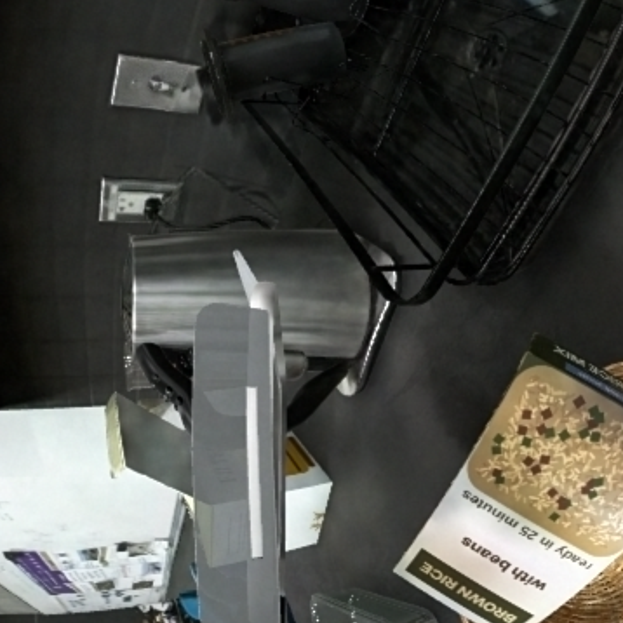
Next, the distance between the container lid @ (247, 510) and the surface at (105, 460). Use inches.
52.2 inches
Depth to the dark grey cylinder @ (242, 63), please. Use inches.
12.8 inches
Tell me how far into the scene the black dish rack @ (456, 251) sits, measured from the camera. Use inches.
6.9 inches
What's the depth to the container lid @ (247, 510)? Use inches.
3.6 inches
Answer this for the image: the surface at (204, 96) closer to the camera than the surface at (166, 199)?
Yes
